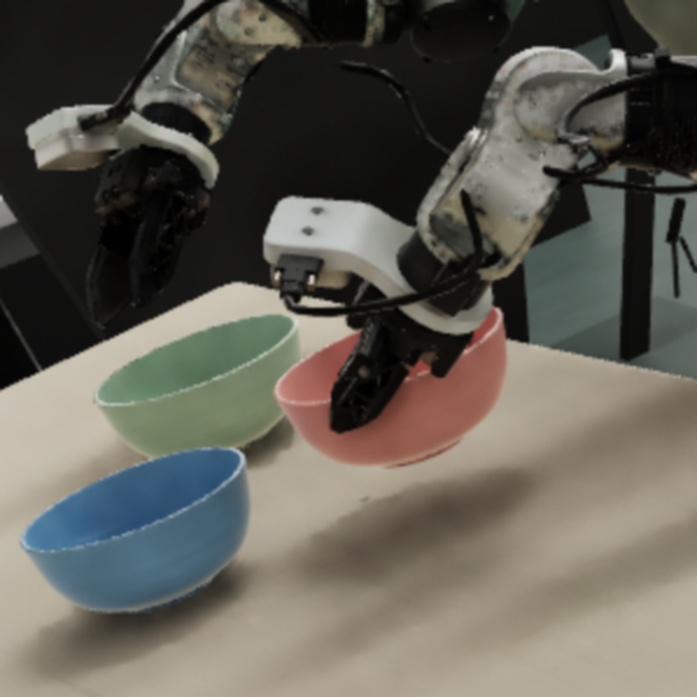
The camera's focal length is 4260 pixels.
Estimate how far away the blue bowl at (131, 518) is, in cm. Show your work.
Actual size ≈ 12.2 cm
Edge pixels: (44, 578), (251, 495)
Size in the image = √((251 − 44)² + (578 − 495)²) = 223 px
Distance from the camera = focal length × actual size / size in the image = 4260 × 12.2 / 223 = 233.1 cm
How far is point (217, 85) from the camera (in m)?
2.67
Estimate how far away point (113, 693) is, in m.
2.23
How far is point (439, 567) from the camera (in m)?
2.24
